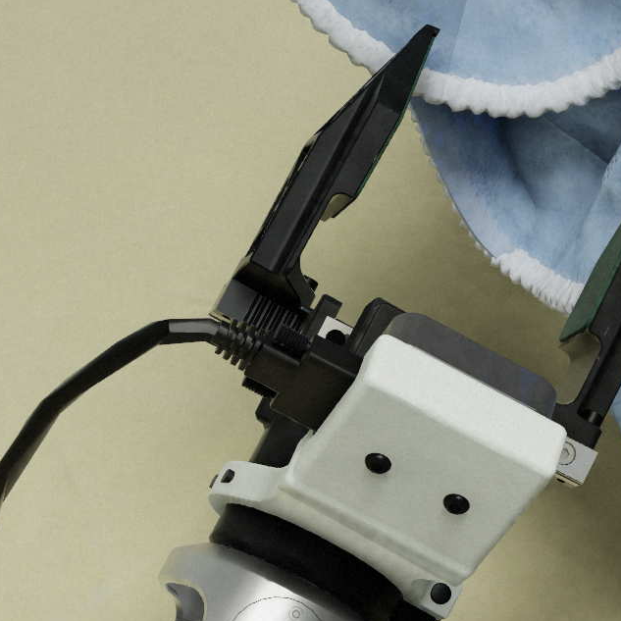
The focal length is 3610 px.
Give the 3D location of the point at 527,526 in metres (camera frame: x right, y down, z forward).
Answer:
(0.068, 0.067, 1.124)

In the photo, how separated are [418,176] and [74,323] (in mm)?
131

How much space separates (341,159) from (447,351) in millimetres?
104

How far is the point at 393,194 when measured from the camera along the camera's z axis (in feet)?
4.03

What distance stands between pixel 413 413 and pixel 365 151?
0.12 metres

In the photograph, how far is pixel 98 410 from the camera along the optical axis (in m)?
1.17

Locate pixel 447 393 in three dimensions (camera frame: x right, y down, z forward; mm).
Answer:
(30, 18, 792)

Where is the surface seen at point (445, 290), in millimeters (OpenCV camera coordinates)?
(45, -6, 1196)

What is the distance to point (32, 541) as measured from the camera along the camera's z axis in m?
1.13

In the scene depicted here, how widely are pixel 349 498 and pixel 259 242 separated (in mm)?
98

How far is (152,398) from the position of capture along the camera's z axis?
1.17 m

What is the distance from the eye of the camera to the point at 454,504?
2.642 feet

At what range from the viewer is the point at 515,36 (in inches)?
36.63

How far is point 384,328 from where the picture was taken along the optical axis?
869 mm

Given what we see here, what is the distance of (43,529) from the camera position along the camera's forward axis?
3.732 feet

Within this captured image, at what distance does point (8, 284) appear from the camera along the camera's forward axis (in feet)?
3.98
